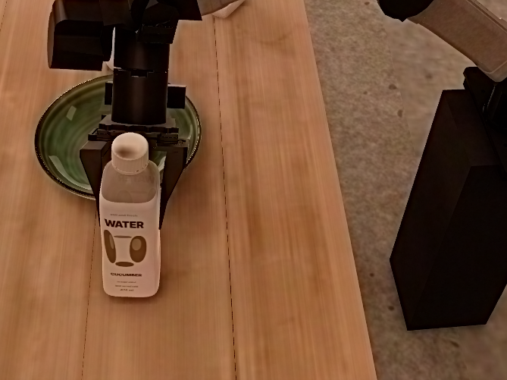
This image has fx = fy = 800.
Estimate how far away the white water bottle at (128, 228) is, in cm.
75.9
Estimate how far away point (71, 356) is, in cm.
82.4
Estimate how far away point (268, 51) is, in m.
1.171
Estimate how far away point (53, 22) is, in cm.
77.7
